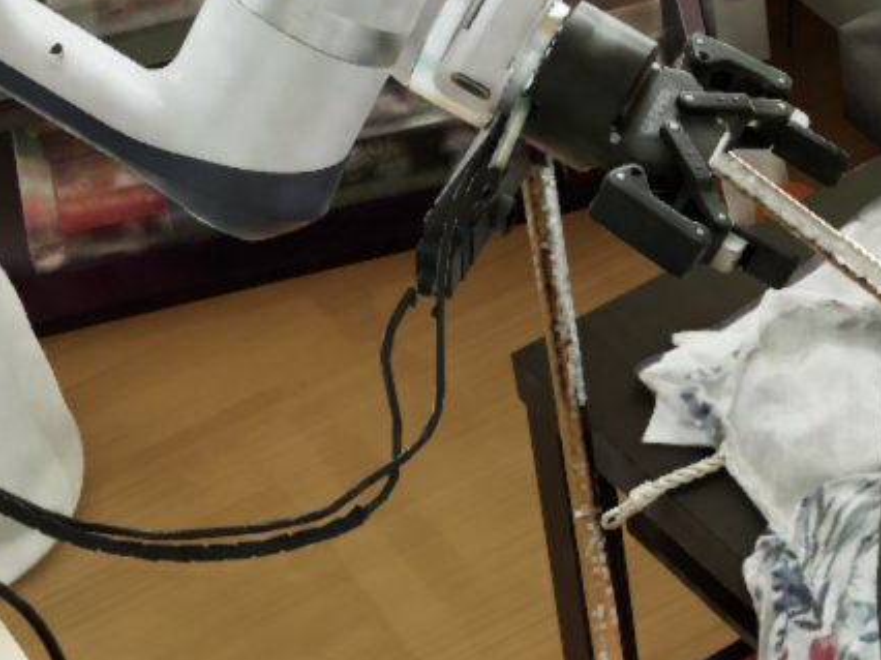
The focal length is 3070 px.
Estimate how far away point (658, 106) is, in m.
1.56
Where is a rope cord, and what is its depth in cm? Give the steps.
Location: (683, 476)
Opposite edges: (602, 521), (721, 453)
Size in the image = √((721 − 602)² + (521 − 453)²) = 137 px
True size ≈ 10.6 cm
Distance = focal length × true size / size in the image = 3070 × 10.6 / 137 = 237.5 cm
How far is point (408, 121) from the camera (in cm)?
332.6
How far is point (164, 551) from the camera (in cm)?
153.5
